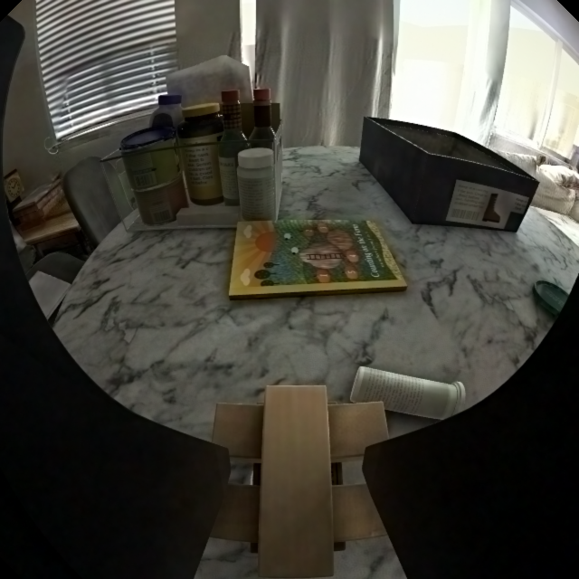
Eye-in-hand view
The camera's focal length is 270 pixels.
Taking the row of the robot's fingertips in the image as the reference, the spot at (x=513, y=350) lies above it.
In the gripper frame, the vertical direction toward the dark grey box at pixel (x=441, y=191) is up.
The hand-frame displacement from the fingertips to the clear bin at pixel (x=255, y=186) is 1.8 inches left, 6.6 inches up and 9.9 inches forward.
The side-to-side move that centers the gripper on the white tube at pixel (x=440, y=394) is 4.2 inches right.
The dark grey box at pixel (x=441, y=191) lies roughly 15.9 inches from the fingertips.
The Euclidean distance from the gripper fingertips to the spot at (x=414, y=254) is 12.5 inches.
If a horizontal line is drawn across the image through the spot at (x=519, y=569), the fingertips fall above it.
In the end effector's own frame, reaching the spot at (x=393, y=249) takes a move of 5.3 inches right, 3.6 inches up and 10.5 inches forward.
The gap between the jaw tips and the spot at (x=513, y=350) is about 10.9 inches.
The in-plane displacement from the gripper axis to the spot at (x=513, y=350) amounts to 9.5 inches right and 0.7 inches down.
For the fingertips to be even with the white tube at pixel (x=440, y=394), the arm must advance 3.2 inches.
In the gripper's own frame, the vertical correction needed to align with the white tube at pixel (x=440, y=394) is 0.9 inches down.
